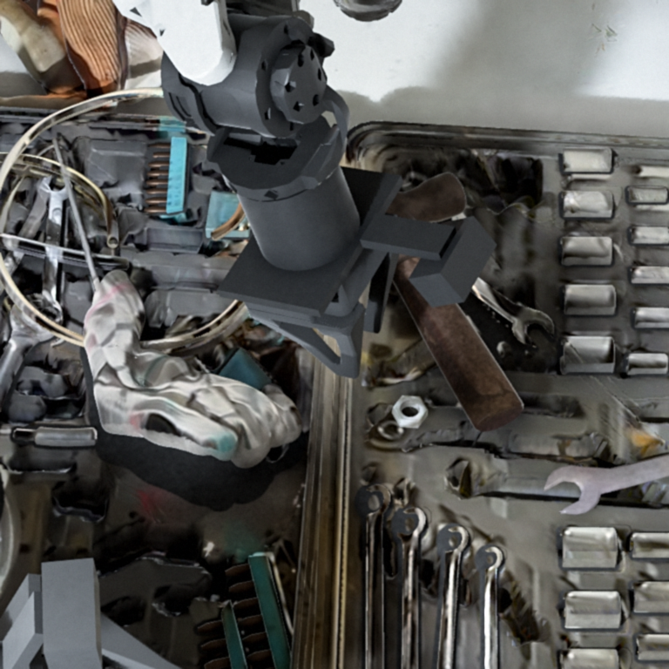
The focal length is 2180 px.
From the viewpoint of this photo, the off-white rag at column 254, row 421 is 4 feet away.
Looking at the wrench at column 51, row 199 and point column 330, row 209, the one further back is the wrench at column 51, row 199.
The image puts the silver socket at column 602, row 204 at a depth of 5 feet.
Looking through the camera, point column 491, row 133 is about 5 feet away.
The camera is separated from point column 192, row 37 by 4 feet.
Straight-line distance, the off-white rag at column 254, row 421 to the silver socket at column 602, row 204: 1 foot.
